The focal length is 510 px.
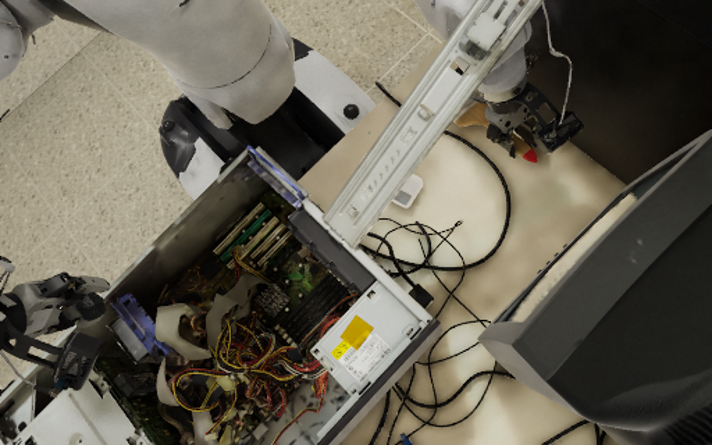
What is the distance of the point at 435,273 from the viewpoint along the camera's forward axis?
3.001ft

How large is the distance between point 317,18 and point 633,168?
1527mm

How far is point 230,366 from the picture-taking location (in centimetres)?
74.1

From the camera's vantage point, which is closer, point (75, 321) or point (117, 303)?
point (75, 321)

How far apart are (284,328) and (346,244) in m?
0.234

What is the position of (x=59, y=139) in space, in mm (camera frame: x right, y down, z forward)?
(-1231, -343, 2100)

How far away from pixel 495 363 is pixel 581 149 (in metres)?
0.417

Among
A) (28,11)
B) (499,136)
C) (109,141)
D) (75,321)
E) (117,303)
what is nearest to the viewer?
(28,11)

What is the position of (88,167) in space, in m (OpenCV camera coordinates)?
(-1.075, -0.221, 2.034)

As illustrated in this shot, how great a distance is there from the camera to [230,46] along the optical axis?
845 millimetres

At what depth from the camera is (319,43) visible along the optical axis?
200.2 cm

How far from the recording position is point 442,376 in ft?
2.833

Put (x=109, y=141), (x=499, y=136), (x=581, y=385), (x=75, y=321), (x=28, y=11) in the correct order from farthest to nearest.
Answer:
(x=109, y=141) > (x=499, y=136) > (x=75, y=321) > (x=28, y=11) > (x=581, y=385)

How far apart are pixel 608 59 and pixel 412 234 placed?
1.389ft

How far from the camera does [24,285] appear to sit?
2.022ft

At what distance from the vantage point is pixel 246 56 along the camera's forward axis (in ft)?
2.931

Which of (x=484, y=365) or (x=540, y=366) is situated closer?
(x=540, y=366)

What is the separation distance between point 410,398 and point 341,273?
257 mm

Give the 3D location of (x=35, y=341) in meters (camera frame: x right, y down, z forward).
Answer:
(-0.364, 0.135, 0.575)

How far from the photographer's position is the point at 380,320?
2.431 ft

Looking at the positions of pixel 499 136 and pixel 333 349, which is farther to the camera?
pixel 499 136

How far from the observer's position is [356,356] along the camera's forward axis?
2.406 feet

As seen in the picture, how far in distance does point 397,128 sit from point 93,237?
1.620m
